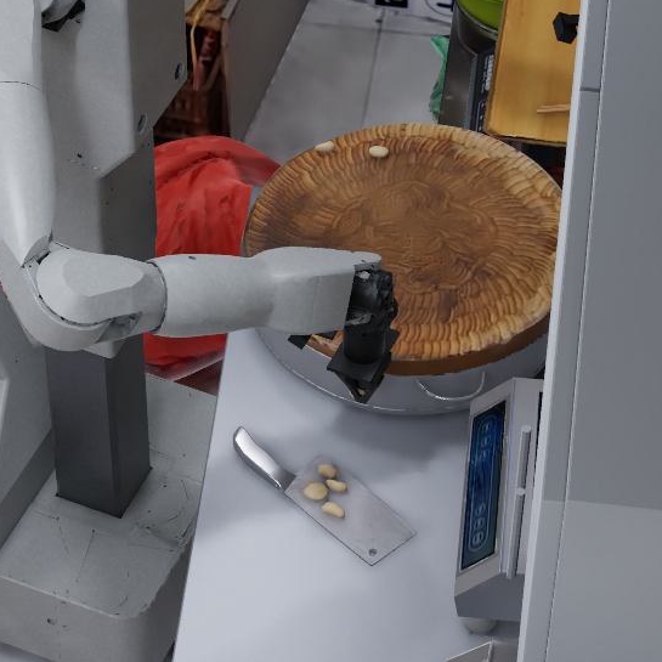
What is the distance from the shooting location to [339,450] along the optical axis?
12.763 ft

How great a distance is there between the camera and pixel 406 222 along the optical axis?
4.024 m

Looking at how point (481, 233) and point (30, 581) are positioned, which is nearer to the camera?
point (481, 233)

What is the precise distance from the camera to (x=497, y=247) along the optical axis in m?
3.985

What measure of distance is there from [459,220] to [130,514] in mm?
866

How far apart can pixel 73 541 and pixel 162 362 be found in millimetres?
523

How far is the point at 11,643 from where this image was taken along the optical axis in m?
4.565

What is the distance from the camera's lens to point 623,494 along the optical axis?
6.447 ft

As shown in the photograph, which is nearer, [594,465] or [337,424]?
[594,465]

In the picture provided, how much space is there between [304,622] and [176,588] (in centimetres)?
85.4

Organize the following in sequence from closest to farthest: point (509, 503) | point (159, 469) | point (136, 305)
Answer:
point (136, 305)
point (509, 503)
point (159, 469)

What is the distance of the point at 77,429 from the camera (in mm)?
4402

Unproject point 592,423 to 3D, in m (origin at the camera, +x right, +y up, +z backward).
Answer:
(0.193, -0.068, -2.012)

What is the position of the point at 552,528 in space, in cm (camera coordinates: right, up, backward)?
(16.1, -14.5, -198.9)

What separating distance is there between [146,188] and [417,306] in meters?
0.483

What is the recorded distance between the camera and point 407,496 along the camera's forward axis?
3.834m

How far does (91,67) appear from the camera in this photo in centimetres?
375.2
